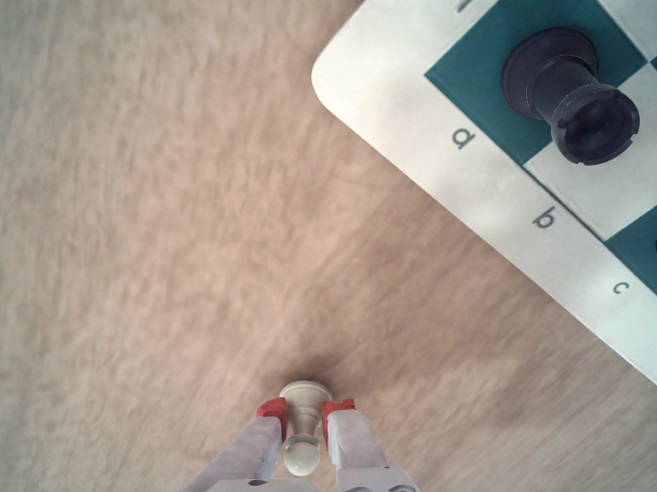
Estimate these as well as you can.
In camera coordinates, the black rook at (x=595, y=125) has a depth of 12 centimeters.
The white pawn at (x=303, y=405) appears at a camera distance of 21 centimeters.
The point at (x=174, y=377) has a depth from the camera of 21 centimeters.
